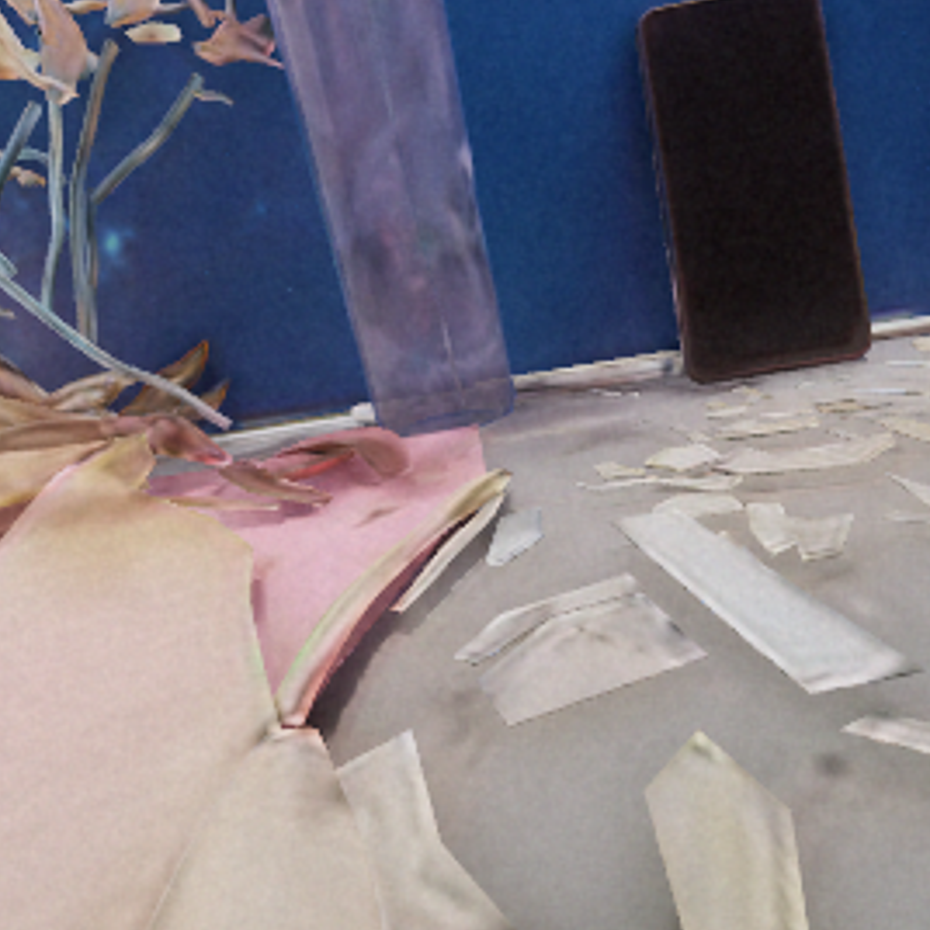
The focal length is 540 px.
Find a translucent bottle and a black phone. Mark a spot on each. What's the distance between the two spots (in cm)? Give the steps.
Translucent bottle: at (369, 46), depth: about 17.5 cm
Black phone: at (720, 203), depth: about 23.4 cm
Gap in the image plane: about 13.4 cm
Depth gap = 23.4 - 17.5 = 5.9 cm
Straight-line distance = sqrt(gap in the image plane^2 + depth gap^2) = sqrt(13.4^2 + 5.9^2) = 14.6 cm
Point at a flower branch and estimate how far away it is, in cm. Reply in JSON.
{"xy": [140, 1], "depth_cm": 20.3}
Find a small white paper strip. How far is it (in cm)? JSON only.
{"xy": [733, 581], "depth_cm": 7.1}
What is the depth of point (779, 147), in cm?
23.2
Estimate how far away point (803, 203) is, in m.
0.231
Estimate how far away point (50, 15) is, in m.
0.191
